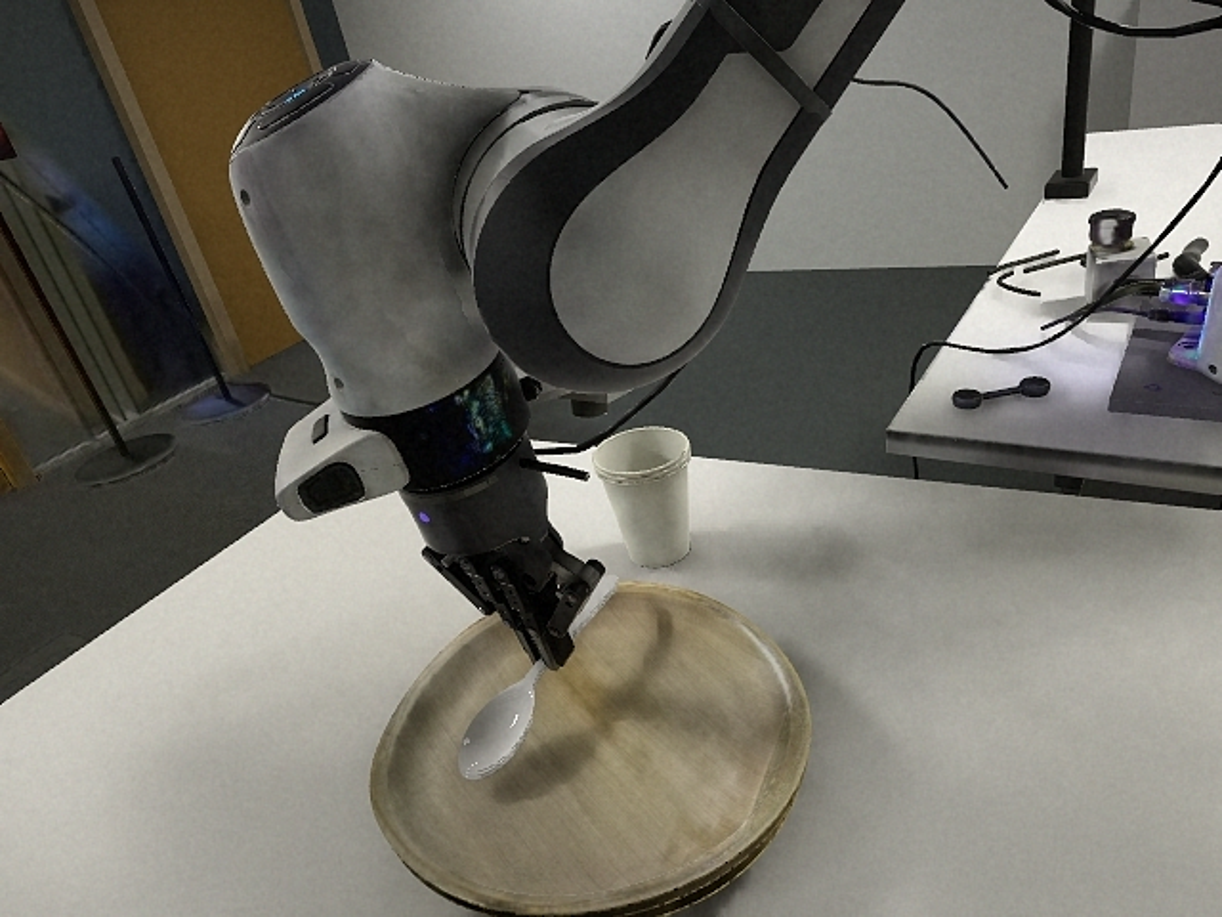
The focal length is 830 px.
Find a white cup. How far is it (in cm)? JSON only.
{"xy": [646, 493], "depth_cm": 64.3}
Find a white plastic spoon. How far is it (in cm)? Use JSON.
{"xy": [476, 749], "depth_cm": 50.0}
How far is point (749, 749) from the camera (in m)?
0.481
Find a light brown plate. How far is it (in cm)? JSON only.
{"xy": [682, 891], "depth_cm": 39.6}
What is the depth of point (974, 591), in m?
0.591
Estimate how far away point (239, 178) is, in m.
0.329
